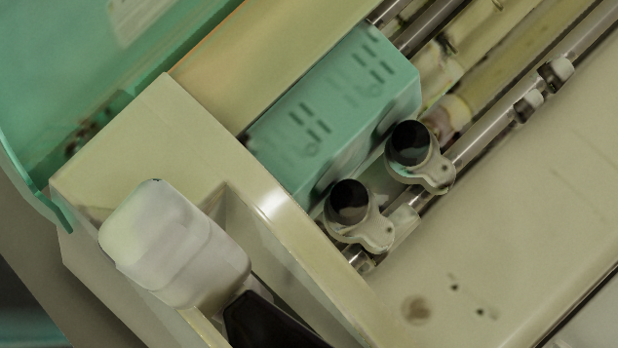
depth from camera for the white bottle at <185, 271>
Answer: 119 centimetres
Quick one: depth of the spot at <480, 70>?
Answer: 135 centimetres
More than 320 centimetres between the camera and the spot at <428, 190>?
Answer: No
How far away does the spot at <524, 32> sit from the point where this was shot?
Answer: 136 centimetres
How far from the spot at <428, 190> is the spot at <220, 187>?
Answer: 12 centimetres
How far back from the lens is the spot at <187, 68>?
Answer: 127 centimetres
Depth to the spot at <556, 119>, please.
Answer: 135 centimetres
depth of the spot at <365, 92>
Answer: 127 centimetres
